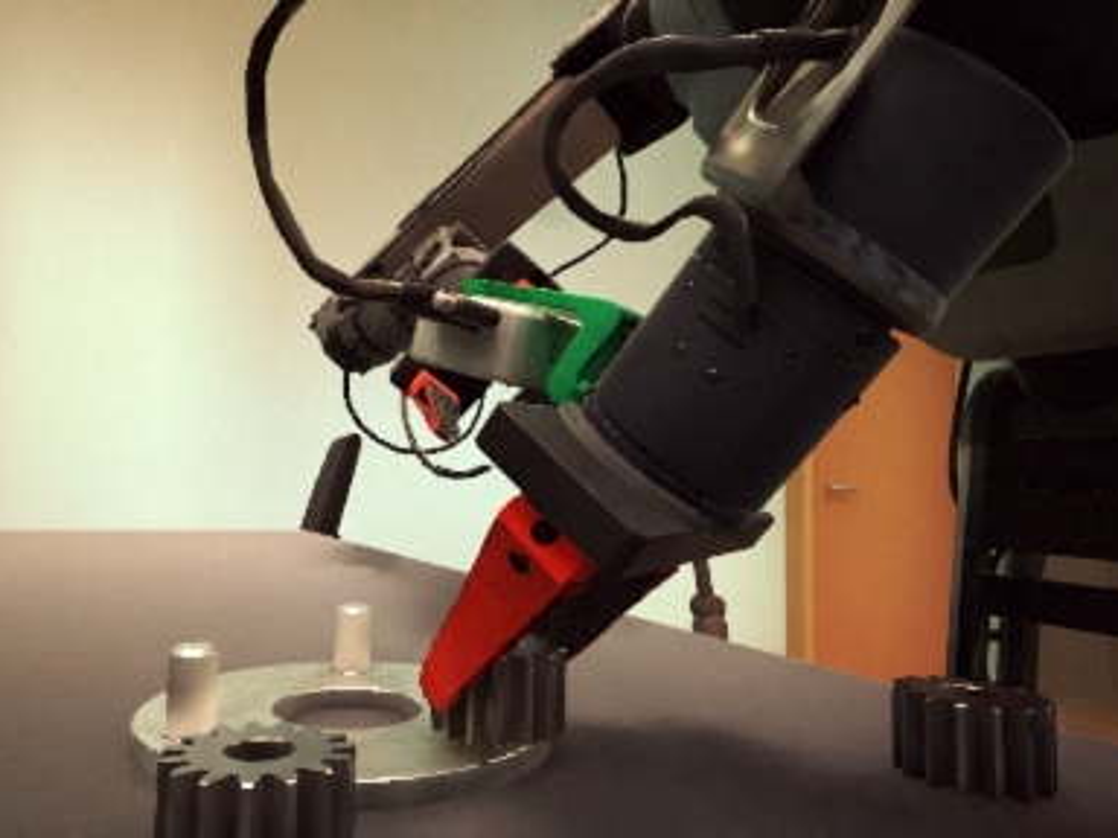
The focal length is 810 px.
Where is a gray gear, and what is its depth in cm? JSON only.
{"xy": [1002, 752], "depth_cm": 22.6}
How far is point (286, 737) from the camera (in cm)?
18.6
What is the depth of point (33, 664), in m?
0.35
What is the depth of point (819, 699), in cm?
33.1
